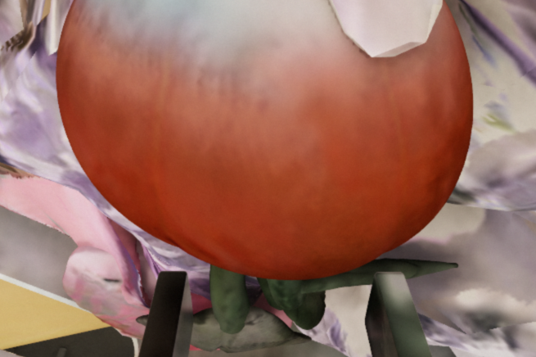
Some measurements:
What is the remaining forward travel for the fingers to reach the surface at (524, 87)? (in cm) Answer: About 1.3cm.
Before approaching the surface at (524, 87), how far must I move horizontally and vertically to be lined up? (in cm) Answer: 5.6cm right, then 5.4cm up.
